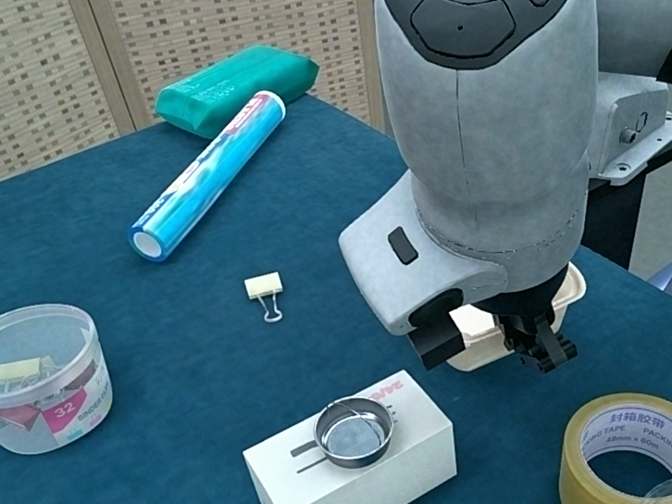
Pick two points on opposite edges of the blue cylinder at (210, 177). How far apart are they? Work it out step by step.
Actual span ≈ 4.2 cm
Edges: (193, 162), (224, 189)
Apparent span = sqrt((224 - 193)^2 + (189 - 162)^2) = 41 px
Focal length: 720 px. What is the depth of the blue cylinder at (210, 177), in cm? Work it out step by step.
Distance from the camera = focal length * actual span / apparent span = 720 * 4.2 / 41 = 73.8 cm
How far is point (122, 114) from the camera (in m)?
1.33
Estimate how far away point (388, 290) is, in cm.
36.8
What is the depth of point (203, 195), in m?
0.75
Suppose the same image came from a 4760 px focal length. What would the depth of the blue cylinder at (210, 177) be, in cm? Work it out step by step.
Distance from the camera = focal length * actual span / apparent span = 4760 * 4.2 / 41 = 487.6 cm
